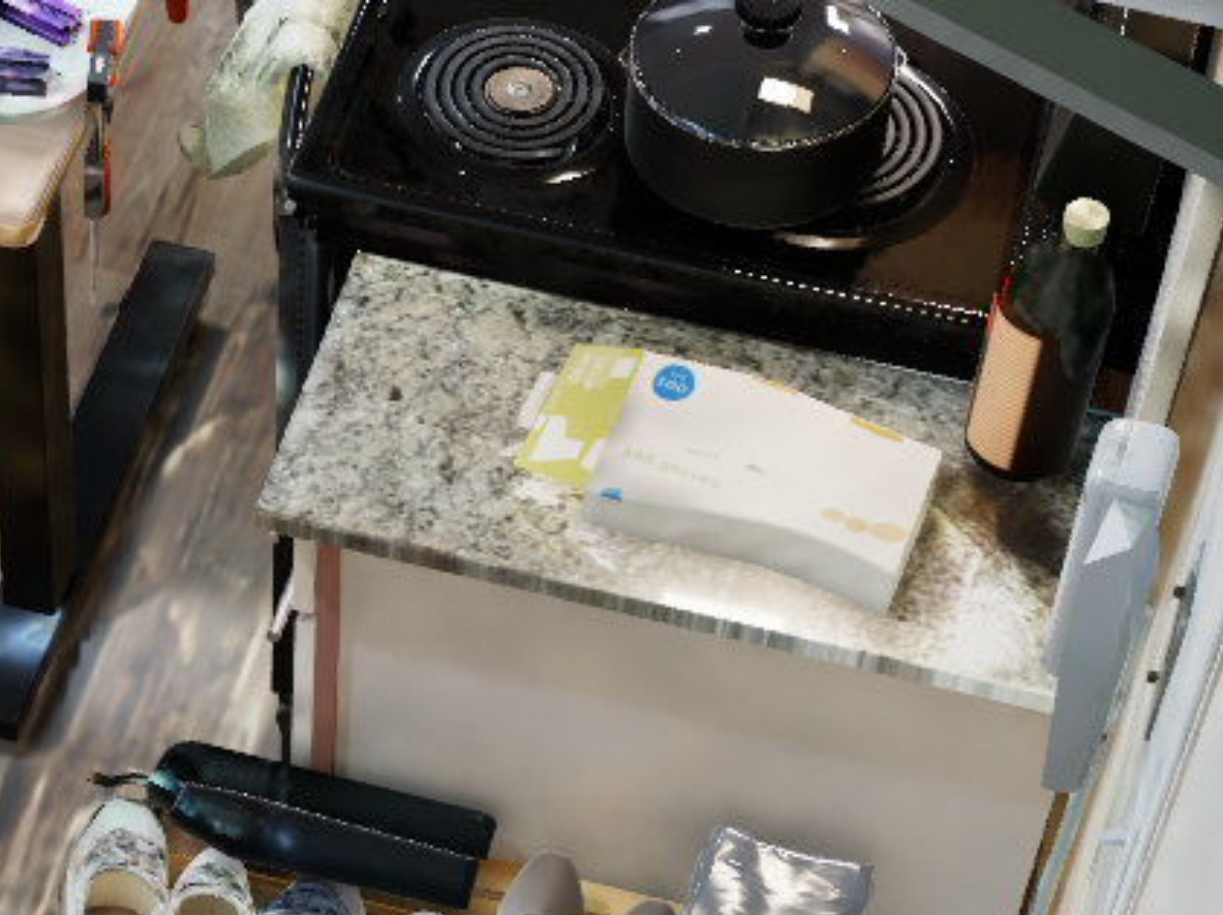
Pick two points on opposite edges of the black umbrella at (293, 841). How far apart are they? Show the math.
Physical size ≈ 25.3 cm
Opposite edges: (171, 807), (472, 891)
Size in the image = √((472 − 171)² + (891 − 807)²) = 313 px
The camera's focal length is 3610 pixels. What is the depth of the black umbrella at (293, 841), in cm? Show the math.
Distance from the camera = focal length × physical size ÷ size in the image = 3610 × 25.3 ÷ 313 = 291.8 cm
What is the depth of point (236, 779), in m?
2.94
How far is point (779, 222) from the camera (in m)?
2.75
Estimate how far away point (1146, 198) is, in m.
2.57
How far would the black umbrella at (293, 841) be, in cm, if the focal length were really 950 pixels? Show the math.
Distance from the camera = focal length × physical size ÷ size in the image = 950 × 25.3 ÷ 313 = 76.8 cm
